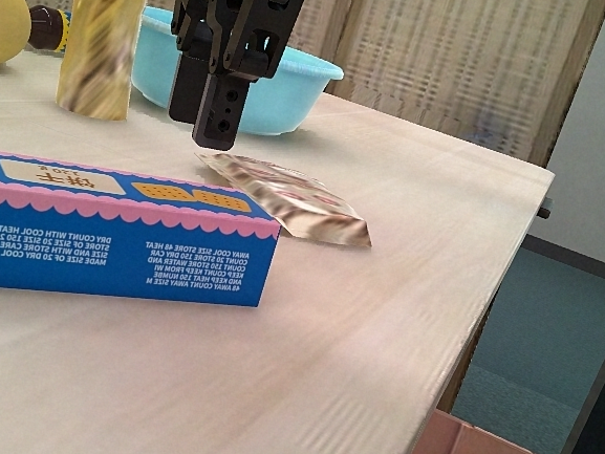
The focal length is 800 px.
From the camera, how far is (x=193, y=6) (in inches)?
17.41

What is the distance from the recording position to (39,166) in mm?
372

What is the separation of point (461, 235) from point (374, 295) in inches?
9.87

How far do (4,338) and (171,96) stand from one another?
202mm

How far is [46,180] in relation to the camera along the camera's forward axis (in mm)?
355

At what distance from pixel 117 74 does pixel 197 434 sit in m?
0.502

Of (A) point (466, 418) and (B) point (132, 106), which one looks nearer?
(B) point (132, 106)

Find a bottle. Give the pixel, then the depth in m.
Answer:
(87, 65), 0.705 m

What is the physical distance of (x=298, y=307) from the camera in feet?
1.415

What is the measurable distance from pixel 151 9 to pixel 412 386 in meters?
0.718

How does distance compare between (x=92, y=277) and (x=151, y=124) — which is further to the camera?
(x=151, y=124)

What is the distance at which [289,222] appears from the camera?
554 mm

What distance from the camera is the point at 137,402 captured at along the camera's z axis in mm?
292

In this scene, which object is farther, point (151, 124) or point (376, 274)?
point (151, 124)

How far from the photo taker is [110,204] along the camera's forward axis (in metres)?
0.354

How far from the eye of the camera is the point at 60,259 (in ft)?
1.155

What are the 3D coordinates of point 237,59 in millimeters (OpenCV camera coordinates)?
(-31, -80, 386)

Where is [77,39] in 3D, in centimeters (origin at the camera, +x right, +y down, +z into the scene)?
(-19.9, -16.6, 70.5)
